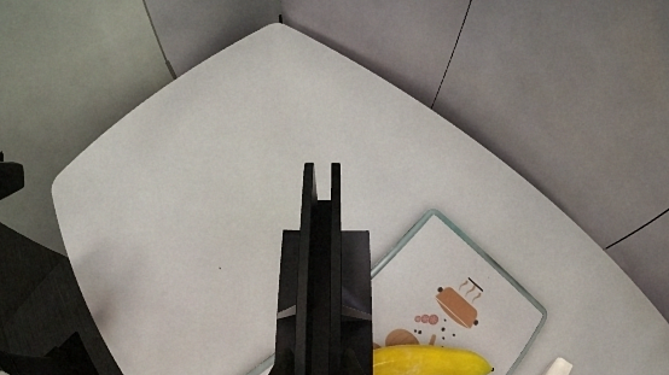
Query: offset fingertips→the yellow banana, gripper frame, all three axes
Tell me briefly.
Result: Roughly 12.6 centimetres right, 11.1 centimetres down and 8.3 centimetres forward.
